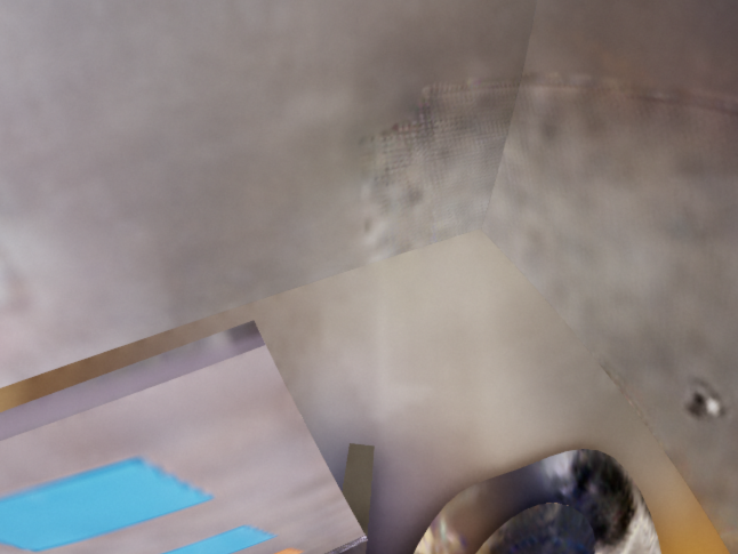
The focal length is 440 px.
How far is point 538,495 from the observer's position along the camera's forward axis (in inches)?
4.64

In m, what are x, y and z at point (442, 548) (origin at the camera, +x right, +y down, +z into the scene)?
(0.022, 0.075, 0.107)

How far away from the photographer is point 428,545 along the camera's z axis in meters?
0.11

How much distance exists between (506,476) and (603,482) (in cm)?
3.4

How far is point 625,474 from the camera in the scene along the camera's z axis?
124mm

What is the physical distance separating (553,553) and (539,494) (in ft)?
0.07

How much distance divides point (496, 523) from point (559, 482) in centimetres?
2.6

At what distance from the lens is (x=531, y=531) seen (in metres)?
0.11

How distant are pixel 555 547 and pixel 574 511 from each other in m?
0.01

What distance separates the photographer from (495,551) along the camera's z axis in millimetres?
102

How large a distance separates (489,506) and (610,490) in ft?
0.14

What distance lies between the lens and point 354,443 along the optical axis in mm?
134

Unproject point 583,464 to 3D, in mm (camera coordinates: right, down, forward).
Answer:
(72, 60, 126)

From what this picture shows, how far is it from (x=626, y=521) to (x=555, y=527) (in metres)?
0.03

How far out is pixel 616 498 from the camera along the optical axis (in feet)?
0.38

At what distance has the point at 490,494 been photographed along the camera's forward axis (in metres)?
0.12

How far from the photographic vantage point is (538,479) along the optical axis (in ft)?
0.40

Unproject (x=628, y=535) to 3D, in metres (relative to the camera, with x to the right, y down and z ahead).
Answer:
(0.084, 0.079, 0.107)
